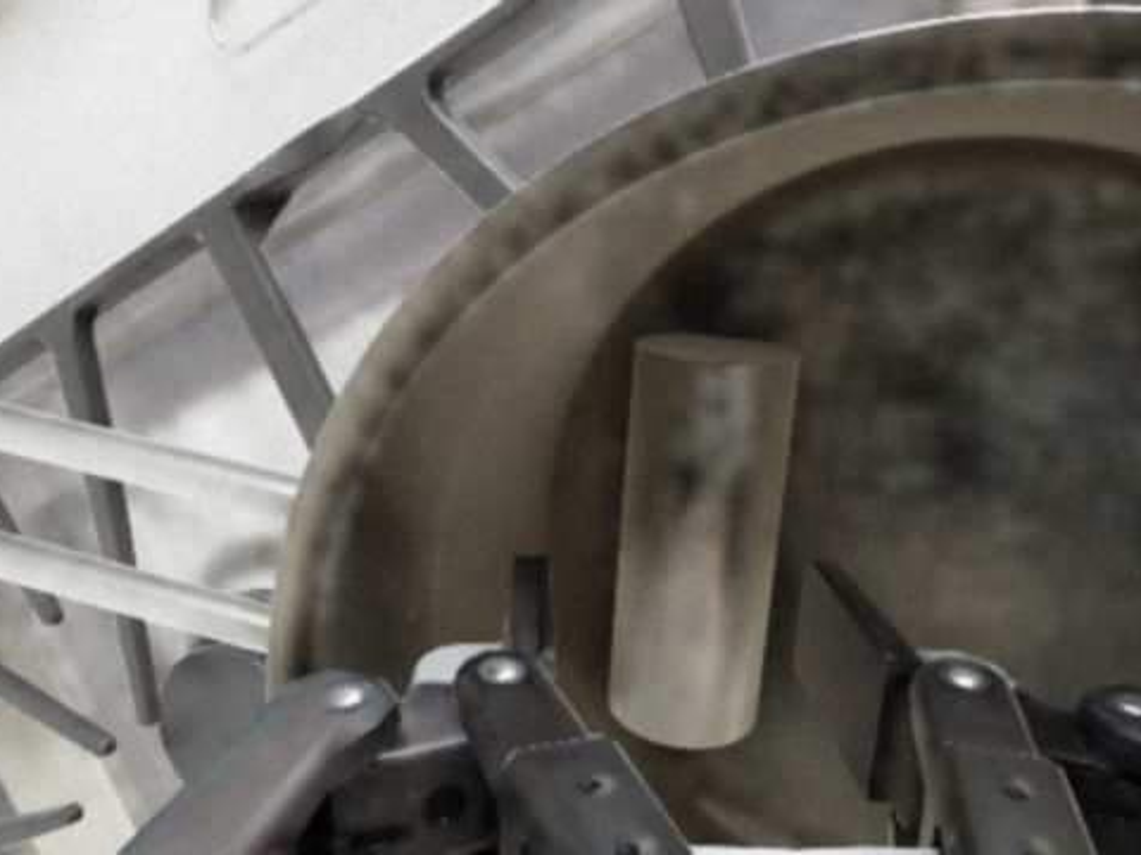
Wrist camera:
The metal cylinder at 707,554 less wide than 6 cm?
yes

How long is it, the metal cylinder at 707,554? Use a full sentence.
Tip to tip, the metal cylinder at 707,554 measures about 8.1 cm.

